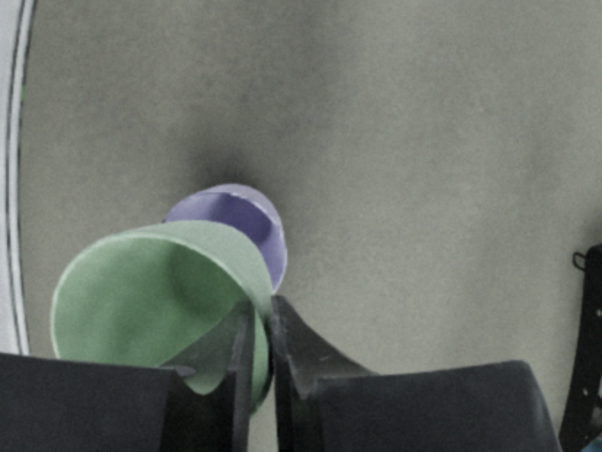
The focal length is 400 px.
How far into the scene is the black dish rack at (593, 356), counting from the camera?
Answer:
roughly 318 mm
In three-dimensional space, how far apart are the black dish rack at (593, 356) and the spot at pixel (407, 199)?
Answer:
roughly 258 mm
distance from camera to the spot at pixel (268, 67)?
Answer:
roughly 308 mm
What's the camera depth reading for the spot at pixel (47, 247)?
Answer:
roughly 338 mm
